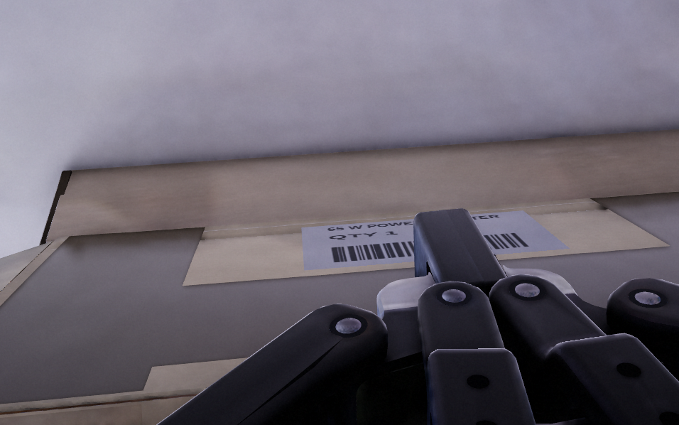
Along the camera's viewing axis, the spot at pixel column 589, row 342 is 11cm out.
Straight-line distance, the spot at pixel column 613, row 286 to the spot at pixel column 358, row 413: 9cm.
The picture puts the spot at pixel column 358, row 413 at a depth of 12cm.
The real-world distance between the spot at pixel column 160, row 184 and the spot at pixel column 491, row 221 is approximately 12cm.
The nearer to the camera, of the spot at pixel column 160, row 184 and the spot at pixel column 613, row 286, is the spot at pixel column 613, row 286.
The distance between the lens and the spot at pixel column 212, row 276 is 22cm.
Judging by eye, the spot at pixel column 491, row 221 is 25cm from the camera.
